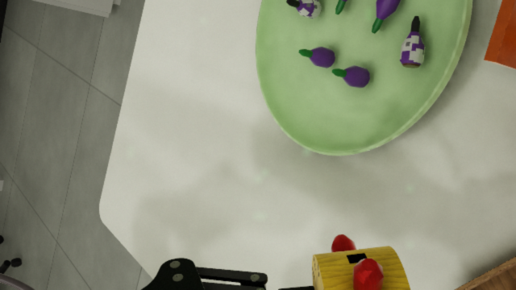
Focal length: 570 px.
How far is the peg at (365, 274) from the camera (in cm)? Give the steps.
Real size ~ 1.2 cm
Edge pixels: (353, 274), (383, 274)
Apparent size = 383 - 353 = 30 px
Depth = focal length * real size / apparent size = 570 * 1.2 / 30 = 22.8 cm
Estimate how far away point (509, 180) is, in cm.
33.8
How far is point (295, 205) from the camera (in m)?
0.47
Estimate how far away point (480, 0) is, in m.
0.36
